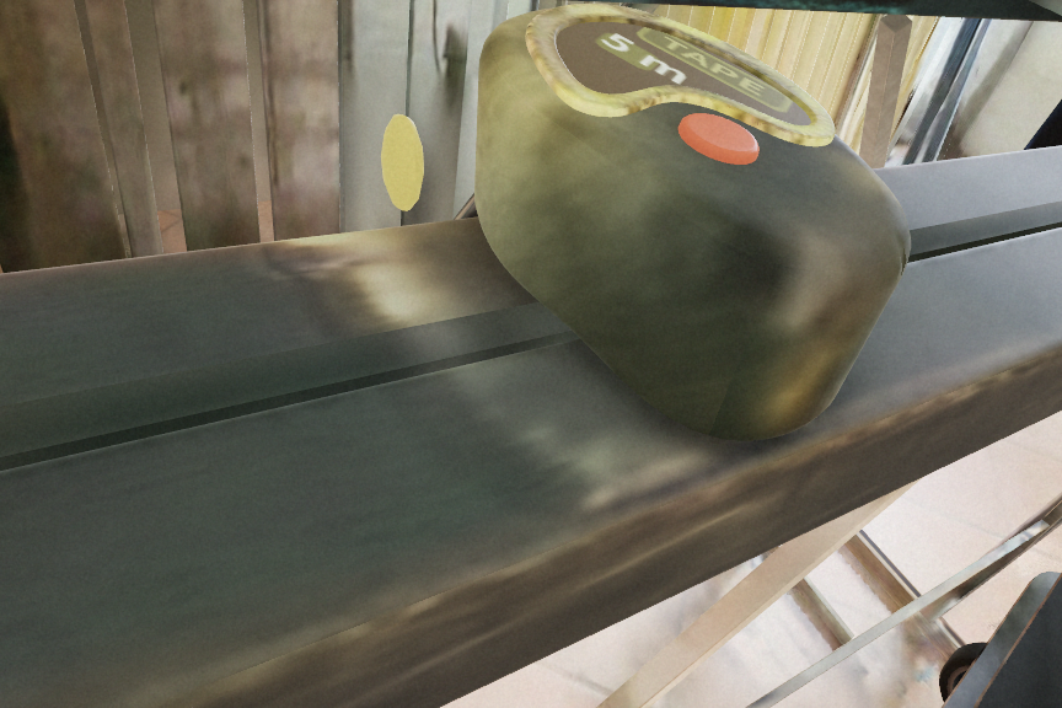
Width across the tape measure, please. Reply in plain English.
Answer: Around 6.8 cm across.
